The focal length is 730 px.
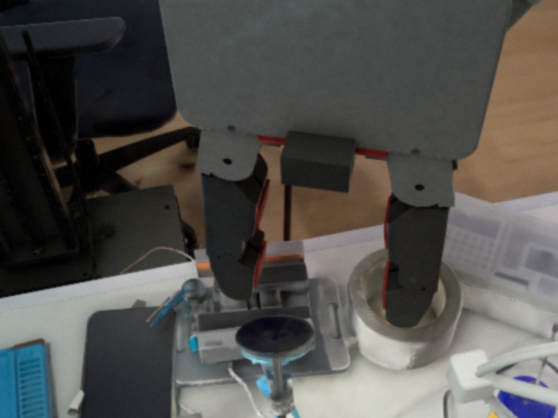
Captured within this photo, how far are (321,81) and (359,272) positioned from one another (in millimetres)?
317

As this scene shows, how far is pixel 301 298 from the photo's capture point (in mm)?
675

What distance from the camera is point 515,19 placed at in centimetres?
49.1

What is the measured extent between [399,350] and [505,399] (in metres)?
0.139

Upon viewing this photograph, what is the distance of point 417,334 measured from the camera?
25.19 inches

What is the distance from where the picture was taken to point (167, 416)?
63.7 centimetres

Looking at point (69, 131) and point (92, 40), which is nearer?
point (92, 40)

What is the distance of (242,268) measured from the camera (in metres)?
0.552

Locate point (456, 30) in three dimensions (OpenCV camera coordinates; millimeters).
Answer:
(86, -87, 356)

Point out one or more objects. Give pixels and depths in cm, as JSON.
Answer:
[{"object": "tape roll", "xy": [369, 327], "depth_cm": 64.5}, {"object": "white cable", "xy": [511, 415], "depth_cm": 32.8}]

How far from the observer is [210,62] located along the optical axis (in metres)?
0.404

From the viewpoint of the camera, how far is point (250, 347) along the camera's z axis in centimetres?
51.4

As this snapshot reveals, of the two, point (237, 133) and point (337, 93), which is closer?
point (337, 93)

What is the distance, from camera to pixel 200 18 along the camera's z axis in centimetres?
38.4

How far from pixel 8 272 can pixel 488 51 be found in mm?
1152

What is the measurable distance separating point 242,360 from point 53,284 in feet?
2.418

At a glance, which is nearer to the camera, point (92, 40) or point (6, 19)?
point (92, 40)

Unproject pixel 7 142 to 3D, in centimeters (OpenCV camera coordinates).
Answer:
(-42.2, -10.4, 113.9)
